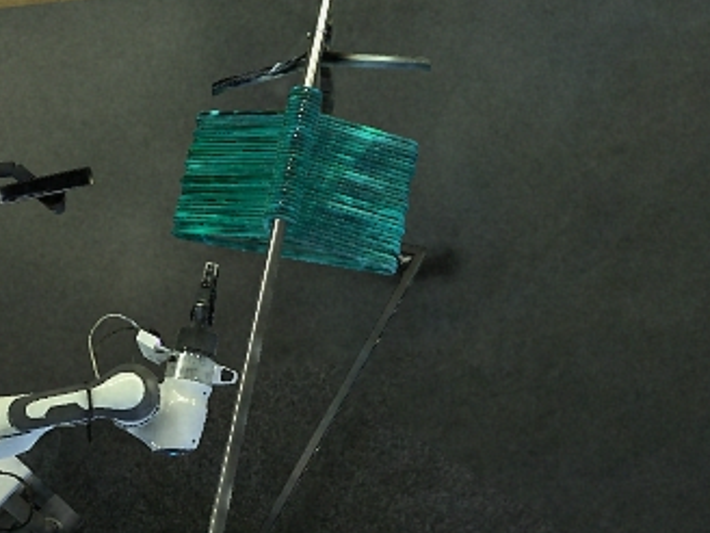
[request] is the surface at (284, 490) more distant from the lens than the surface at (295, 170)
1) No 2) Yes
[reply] 2) Yes
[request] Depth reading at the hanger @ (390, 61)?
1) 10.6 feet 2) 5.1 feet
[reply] 1) 10.6 feet
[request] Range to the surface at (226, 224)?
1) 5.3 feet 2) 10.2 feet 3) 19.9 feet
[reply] 2) 10.2 feet
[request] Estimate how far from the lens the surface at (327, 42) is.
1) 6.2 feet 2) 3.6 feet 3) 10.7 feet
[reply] 3) 10.7 feet
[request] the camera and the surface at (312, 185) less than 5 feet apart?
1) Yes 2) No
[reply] 2) No
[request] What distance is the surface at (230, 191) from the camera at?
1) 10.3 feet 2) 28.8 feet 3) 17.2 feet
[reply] 1) 10.3 feet
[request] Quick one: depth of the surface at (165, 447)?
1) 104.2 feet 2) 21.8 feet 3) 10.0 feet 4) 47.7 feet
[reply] 3) 10.0 feet
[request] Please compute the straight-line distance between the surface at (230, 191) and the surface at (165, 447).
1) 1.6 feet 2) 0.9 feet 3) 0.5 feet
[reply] 1) 1.6 feet
